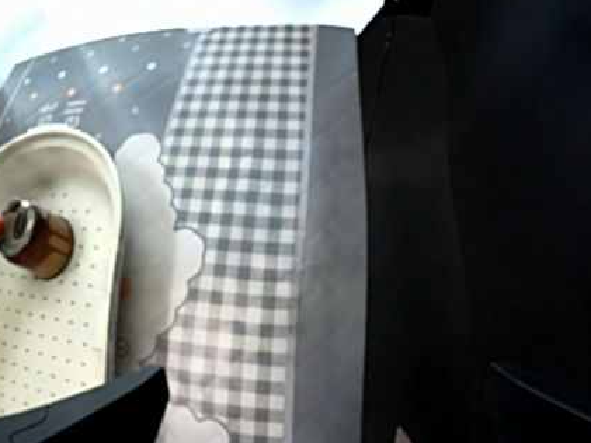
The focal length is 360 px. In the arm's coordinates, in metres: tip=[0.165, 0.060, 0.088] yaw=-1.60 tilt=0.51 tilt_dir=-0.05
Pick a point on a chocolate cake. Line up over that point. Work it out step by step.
Chocolate cake: at (24, 226)
Spot straight below the gripper: (320, 367)
Gap right in the image ≈ -0.222 m
Gap up in the image ≈ 0.077 m
Image right, in the arm's axes = (cos(yaw), sin(yaw)) = (cos(-1.60), sin(-1.60)) = (-0.029, -1.000)
Image up, in the arm's axes = (-sin(yaw), cos(yaw)) = (1.000, -0.029)
Move = gap right × image right + gap up × image up = -0.222 × (-0.029, -1.000) + 0.077 × (1.000, -0.029) = (0.083, 0.220) m
New position = tip + move = (0.165, 0.060) + (0.083, 0.220) = (0.248, 0.280) m
Distance to move = √(0.083² + 0.220²) = 0.235 m
Lined up before the move (within 0.02 m)? 0.235 ≥ 0.02, so no
